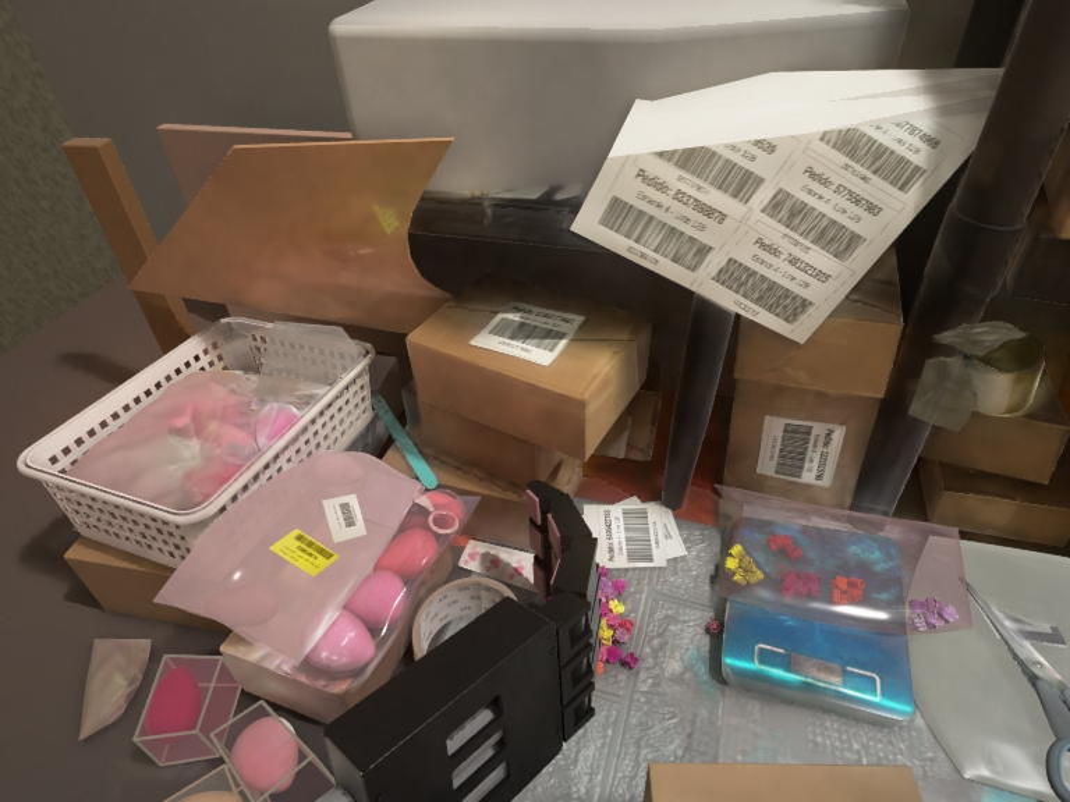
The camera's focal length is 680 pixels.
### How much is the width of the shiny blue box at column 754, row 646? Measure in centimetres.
6.5 centimetres

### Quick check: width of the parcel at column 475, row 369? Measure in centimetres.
18.7 centimetres

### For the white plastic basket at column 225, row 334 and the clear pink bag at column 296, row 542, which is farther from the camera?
the white plastic basket

